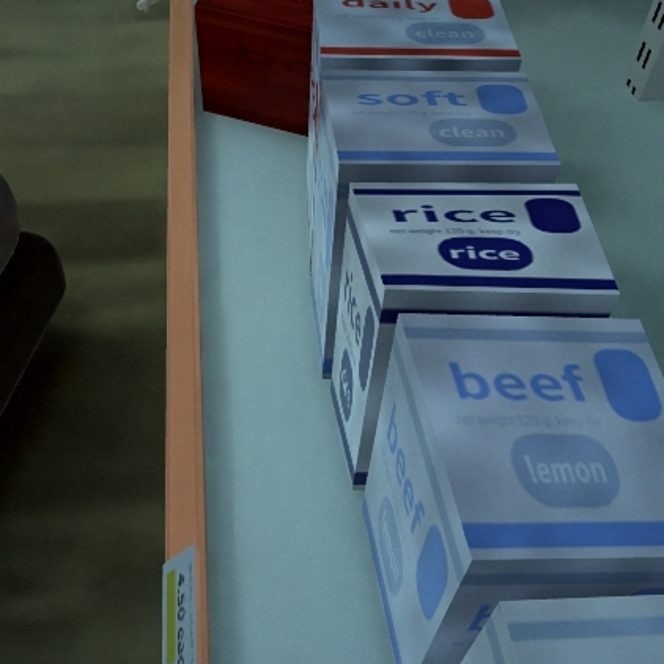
Has the spot at pixel 516,199 got more than 0.2 m of space between it and the camera?
[a] No
[b] Yes
b
Range to the spot at pixel 74,485?
[a] 0.27 m
[b] 0.55 m
b
distance camera the spot at pixel 384,36
[a] 0.21 m
[b] 0.36 m
b
How far off is the spot at pixel 74,485 from the spot at pixel 516,199?
[a] 0.21 m
[b] 0.38 m
b
Length of the straight line joining the spot at pixel 384,36 and the spot at pixel 129,151?
[a] 0.45 m
[b] 0.92 m
a
